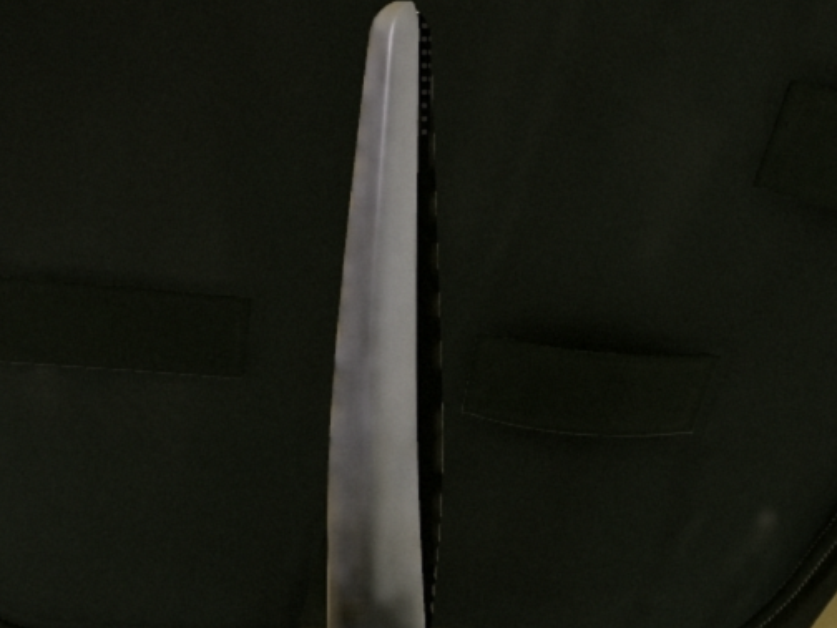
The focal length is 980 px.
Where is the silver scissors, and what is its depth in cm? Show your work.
Location: (382, 597)
Endpoints: (332, 386), (441, 390)
Size in the image = √((441 − 332)² + (390 − 386)²) = 109 px
Real size ≈ 1.0 cm
Depth = focal length × real size / size in the image = 980 × 1.0 / 109 = 9.0 cm
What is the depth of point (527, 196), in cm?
15.5
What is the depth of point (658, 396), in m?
0.170
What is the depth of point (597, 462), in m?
0.183
